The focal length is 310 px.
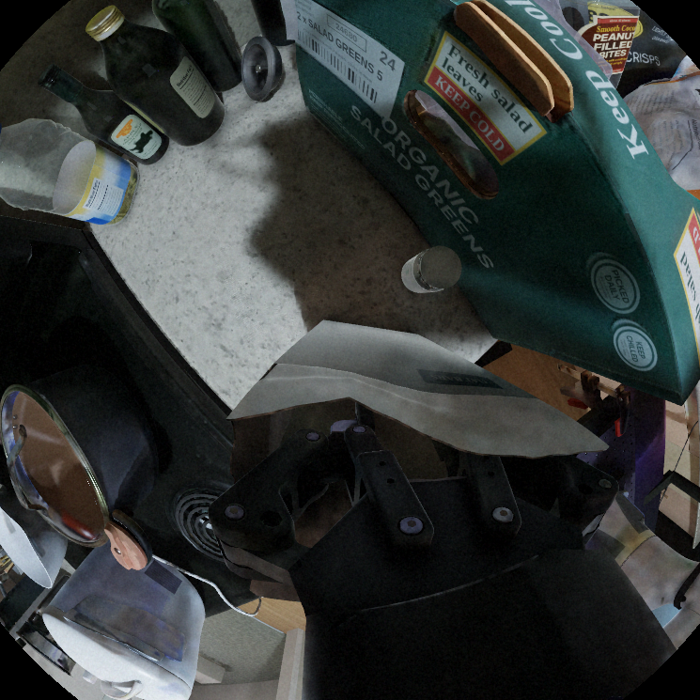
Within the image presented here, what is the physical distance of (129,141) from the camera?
255 mm

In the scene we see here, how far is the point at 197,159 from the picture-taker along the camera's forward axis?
0.337m

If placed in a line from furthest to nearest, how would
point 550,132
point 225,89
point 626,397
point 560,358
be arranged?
point 626,397, point 225,89, point 560,358, point 550,132

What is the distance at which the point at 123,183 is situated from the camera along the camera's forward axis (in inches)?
12.00

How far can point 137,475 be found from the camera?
0.939ft

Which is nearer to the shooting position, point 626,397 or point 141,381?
point 141,381

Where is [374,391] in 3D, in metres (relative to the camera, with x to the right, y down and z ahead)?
(0.007, 0.012, 0.087)

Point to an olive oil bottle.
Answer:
(167, 101)

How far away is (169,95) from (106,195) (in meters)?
0.165

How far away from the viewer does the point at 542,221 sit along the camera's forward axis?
144mm

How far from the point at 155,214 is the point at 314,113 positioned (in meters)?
0.262

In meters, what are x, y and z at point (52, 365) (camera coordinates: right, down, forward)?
(-0.498, 0.029, 0.341)

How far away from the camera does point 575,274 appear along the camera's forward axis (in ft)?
0.482

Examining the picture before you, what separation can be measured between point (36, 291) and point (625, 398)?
0.945 m

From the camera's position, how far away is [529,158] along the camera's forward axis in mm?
117

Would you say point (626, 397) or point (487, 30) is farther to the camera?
point (626, 397)

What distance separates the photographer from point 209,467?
36.7 centimetres

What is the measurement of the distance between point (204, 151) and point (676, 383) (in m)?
0.543

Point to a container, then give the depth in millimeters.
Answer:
(181, 611), 312 millimeters

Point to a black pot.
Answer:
[98,398]

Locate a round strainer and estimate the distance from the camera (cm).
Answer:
[265, 70], 28.6 cm
